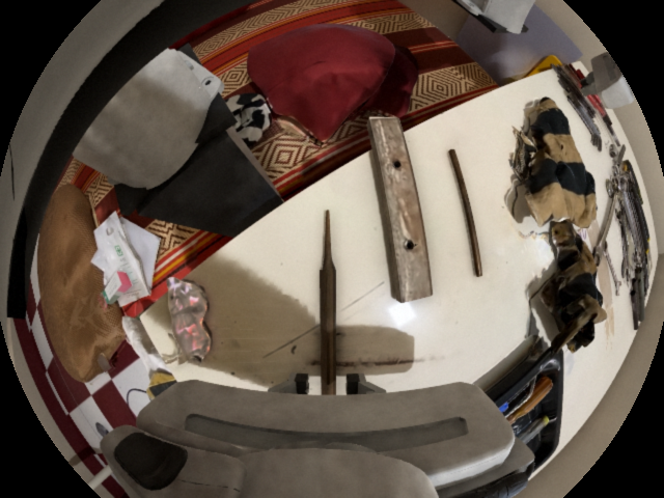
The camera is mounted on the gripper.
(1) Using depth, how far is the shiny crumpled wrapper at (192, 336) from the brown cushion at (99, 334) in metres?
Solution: It's about 0.65 m.
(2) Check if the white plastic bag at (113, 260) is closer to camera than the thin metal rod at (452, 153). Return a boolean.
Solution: False
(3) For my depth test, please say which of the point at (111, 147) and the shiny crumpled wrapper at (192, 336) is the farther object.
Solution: The farther one is the shiny crumpled wrapper at (192, 336).
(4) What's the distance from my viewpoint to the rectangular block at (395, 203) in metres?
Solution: It's roughly 0.18 m from the lens.
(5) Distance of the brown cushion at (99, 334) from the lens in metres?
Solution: Maybe 0.42 m.
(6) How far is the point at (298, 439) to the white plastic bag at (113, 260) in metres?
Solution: Approximately 0.78 m.
